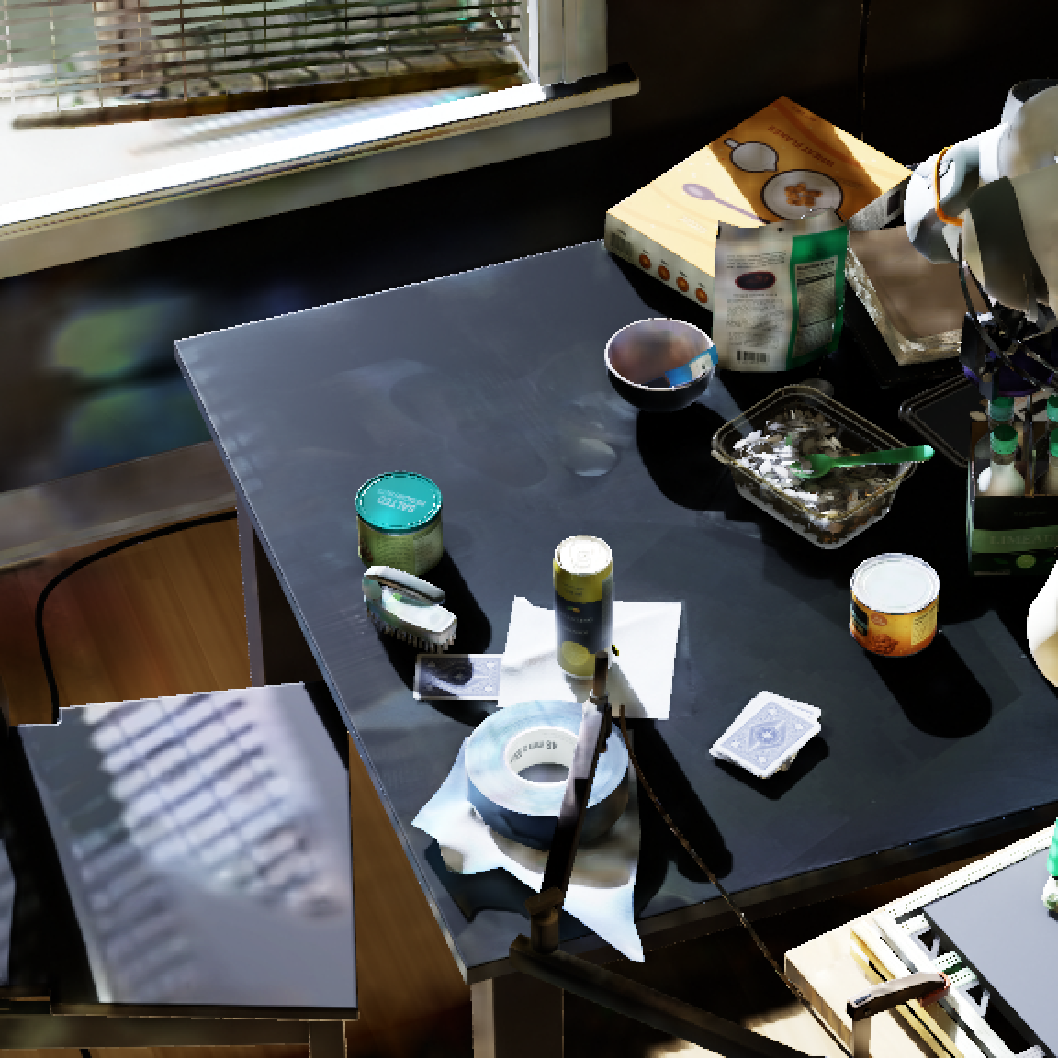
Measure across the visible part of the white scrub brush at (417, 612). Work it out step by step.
True span ≈ 10.4 cm
Edges: (362, 588), (455, 628)
Apparent span = √((455 − 362)² + (628 − 588)²) = 101 px
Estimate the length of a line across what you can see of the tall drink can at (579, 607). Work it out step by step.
True span ≈ 5.6 cm
Edges: (555, 607), (613, 607)
Apparent span = 613 − 555 = 58 px
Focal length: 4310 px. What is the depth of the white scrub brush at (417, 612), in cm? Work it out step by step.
Depth = focal length × true span / apparent span = 4310 × 10.4 / 101 = 443.8 cm
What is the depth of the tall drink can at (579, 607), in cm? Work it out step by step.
Depth = focal length × true span / apparent span = 4310 × 5.6 / 58 = 416.1 cm
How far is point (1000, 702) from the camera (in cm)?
418.0
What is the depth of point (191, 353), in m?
4.551
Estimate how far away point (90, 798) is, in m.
4.470
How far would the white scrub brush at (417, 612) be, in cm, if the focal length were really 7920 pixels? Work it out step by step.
Depth = focal length × true span / apparent span = 7920 × 10.4 / 101 = 815.5 cm
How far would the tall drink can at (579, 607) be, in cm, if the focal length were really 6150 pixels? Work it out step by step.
Depth = focal length × true span / apparent span = 6150 × 5.6 / 58 = 593.8 cm
